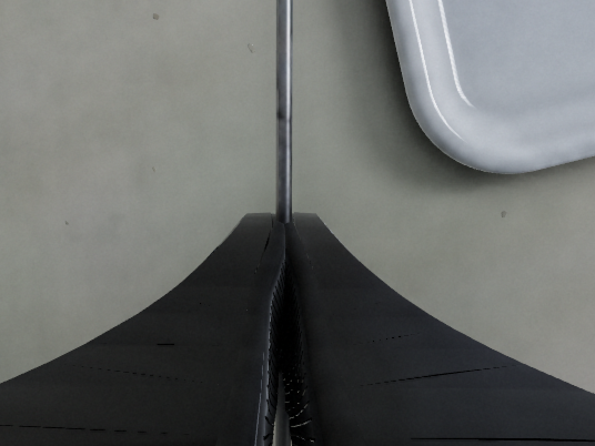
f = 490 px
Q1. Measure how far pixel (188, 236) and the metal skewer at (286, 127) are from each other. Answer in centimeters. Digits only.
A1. 9.0

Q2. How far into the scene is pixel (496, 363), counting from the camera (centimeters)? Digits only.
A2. 4.0

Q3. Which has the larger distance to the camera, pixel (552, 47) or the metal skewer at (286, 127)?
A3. pixel (552, 47)

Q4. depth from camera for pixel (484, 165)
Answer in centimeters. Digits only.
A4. 14.8

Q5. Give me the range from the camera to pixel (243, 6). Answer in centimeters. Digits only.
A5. 15.0

